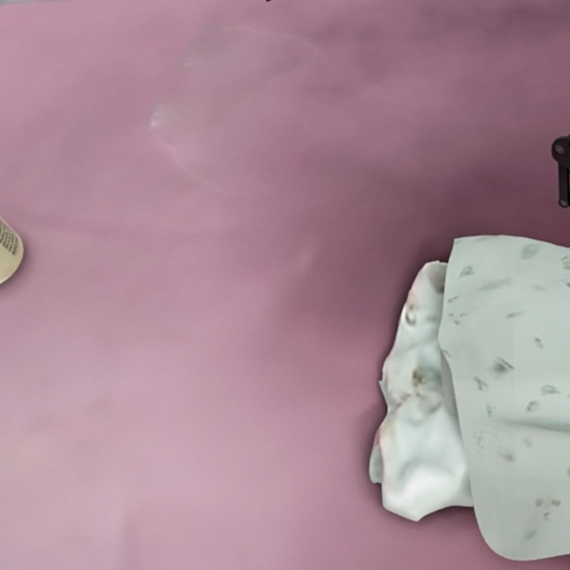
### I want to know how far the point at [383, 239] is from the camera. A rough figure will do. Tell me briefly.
58 cm.

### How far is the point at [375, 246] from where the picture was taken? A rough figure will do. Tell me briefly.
Maybe 58 cm.

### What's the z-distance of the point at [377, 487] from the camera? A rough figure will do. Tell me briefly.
Close to 48 cm.

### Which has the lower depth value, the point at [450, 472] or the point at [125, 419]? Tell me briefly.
The point at [450, 472], I think.

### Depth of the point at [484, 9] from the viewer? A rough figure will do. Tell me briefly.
Its depth is about 70 cm.

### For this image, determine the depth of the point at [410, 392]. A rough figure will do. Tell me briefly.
Roughly 49 cm from the viewpoint.

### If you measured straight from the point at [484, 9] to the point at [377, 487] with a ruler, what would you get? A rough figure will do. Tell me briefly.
53 cm

